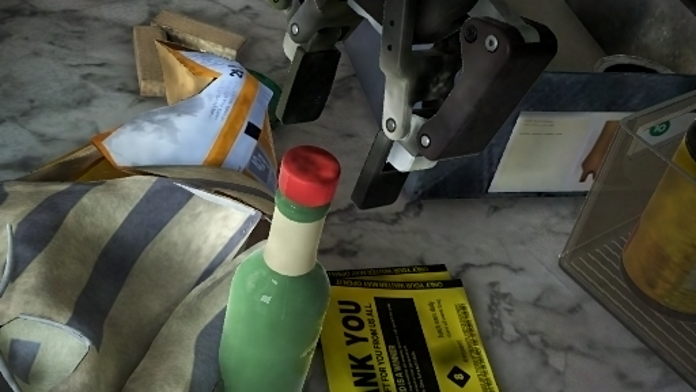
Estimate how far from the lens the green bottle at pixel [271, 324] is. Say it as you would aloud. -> four hundred thirty-two millimetres
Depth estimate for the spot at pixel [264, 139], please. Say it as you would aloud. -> six hundred three millimetres
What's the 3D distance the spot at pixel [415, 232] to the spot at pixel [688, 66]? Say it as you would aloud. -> three hundred nine millimetres
